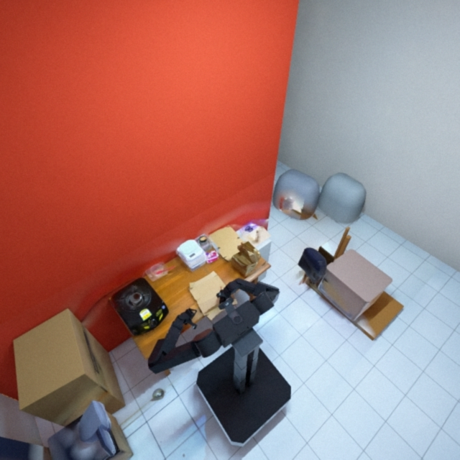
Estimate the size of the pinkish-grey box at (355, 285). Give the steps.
Real size ≈ 56.8 cm
Edges: (330, 263), (374, 301)
Size in pixels = √((374 − 330)² + (301 − 263)²) = 58 px
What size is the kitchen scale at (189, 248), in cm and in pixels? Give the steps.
Real size ≈ 15.1 cm
Edges: (184, 255), (196, 243)
Size in pixels = √((196 − 184)² + (255 − 243)²) = 17 px
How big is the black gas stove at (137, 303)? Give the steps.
Real size ≈ 41.4 cm
Edges: (125, 285), (154, 328)
Size in pixels = √((154 − 125)² + (328 − 285)²) = 52 px
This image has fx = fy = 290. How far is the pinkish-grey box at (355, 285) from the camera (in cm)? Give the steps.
Distance = focal length × real size / size in pixels = 290 × 56.8 / 58 = 284.0 cm
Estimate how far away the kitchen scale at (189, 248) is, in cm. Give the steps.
Distance = focal length × real size / size in pixels = 290 × 15.1 / 17 = 257.6 cm
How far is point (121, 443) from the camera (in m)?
2.107
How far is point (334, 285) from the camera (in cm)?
285.8
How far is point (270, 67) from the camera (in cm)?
200.7
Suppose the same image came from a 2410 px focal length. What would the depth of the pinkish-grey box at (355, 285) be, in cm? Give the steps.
Distance = focal length × real size / size in pixels = 2410 × 56.8 / 58 = 2360.1 cm
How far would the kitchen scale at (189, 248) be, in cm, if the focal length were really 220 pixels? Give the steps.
Distance = focal length × real size / size in pixels = 220 × 15.1 / 17 = 195.4 cm
